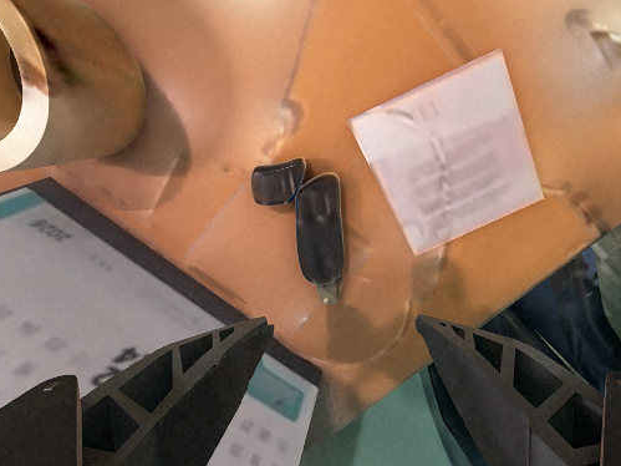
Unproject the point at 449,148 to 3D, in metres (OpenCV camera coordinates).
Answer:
(0.092, -0.056, 0.165)

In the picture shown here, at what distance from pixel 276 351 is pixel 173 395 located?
0.177 meters

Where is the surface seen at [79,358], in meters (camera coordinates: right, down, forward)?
(-0.118, 0.064, 0.166)

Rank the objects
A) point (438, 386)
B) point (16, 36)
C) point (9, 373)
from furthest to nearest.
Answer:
1. point (438, 386)
2. point (9, 373)
3. point (16, 36)

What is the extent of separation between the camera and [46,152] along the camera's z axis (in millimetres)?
143

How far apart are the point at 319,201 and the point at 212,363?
0.384ft

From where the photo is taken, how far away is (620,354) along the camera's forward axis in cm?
41.2

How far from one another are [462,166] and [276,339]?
0.646ft

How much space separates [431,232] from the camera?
0.616 ft

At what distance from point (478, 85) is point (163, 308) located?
24.8 cm

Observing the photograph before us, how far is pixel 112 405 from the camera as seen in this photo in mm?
71

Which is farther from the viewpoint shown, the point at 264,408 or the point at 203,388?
the point at 264,408

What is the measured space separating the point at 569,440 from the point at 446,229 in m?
0.144

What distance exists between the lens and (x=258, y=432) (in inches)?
7.57

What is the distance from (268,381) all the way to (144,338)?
0.088 meters

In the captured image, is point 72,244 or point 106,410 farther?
point 72,244

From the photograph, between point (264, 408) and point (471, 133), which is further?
point (264, 408)

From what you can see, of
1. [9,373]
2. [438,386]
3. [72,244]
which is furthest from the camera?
[438,386]

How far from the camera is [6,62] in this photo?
0.612 ft

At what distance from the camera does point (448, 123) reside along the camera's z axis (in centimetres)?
16.0

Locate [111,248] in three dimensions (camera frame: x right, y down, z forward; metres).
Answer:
(-0.130, 0.008, 0.206)

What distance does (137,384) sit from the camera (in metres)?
0.078

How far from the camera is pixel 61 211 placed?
0.672ft
